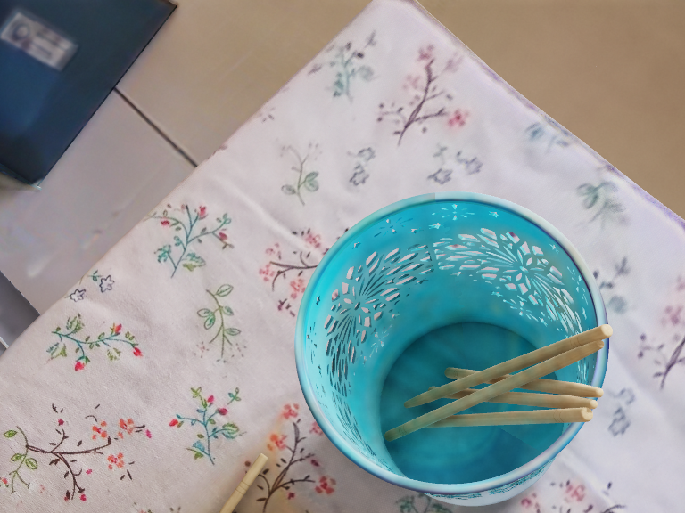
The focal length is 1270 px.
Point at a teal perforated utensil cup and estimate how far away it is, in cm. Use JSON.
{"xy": [474, 330], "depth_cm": 68.8}
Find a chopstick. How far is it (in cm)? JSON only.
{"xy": [515, 417], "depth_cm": 55.1}
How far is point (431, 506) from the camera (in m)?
0.67
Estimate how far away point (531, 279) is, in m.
0.60
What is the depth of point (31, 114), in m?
1.27
